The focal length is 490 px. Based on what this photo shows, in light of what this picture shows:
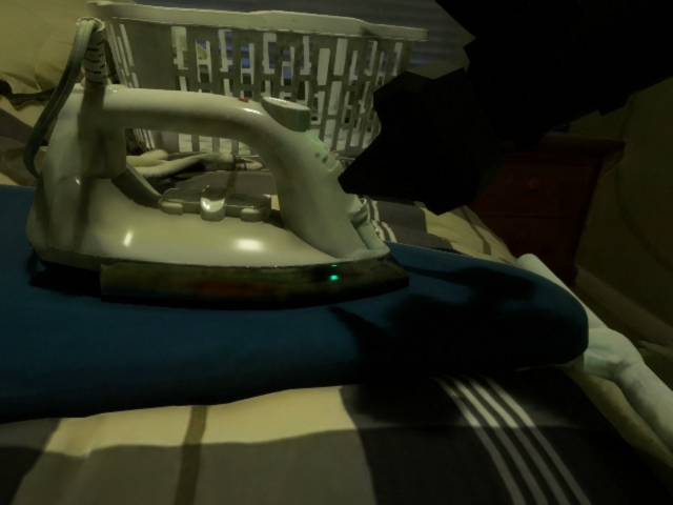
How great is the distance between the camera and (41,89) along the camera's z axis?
833mm

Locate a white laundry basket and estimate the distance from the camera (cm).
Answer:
(146, 48), 72.7 cm

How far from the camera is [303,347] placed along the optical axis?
29.0 centimetres

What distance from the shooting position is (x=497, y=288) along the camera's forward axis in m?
0.382

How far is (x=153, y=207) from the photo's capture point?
33.8cm

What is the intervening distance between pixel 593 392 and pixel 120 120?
0.349 meters

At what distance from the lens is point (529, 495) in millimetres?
219

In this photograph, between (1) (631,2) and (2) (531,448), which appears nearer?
(1) (631,2)

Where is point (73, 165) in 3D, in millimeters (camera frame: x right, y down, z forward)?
(-164, -54, 308)

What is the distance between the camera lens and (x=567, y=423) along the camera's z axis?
0.884ft

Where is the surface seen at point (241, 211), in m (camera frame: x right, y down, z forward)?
(-0.064, -0.027, 0.333)

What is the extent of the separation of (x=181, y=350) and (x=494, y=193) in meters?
1.790

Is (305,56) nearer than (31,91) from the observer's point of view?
No

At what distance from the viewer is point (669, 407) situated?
33.3cm

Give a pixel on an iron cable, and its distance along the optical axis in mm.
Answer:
(94,69), 303 mm

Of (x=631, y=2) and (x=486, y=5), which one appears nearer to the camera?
(x=631, y=2)

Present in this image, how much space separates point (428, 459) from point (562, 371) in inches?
5.91

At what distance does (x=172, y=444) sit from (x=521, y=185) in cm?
188.1

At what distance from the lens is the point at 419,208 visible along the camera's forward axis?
2.001ft
